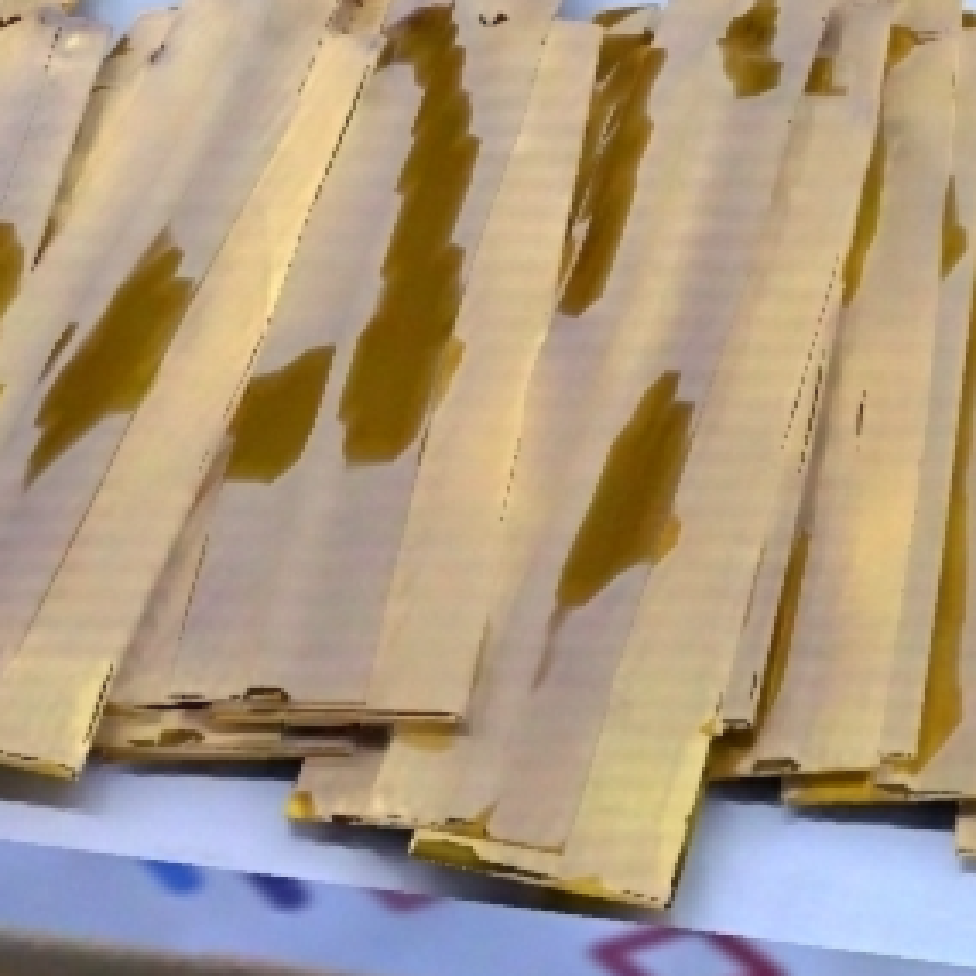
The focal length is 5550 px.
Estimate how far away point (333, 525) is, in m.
0.723
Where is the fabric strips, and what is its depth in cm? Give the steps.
Position in the image: (436, 268)
Opposite edges: (278, 304), (533, 362)
Apparent size = sqrt((533 - 278)**2 + (362 - 304)**2) = 262 px
True size ~ 3.8 cm
Distance = focal length * true size / apparent size = 5550 * 3.8 / 262 = 80.5 cm
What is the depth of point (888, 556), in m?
0.717
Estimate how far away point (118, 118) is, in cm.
83.9
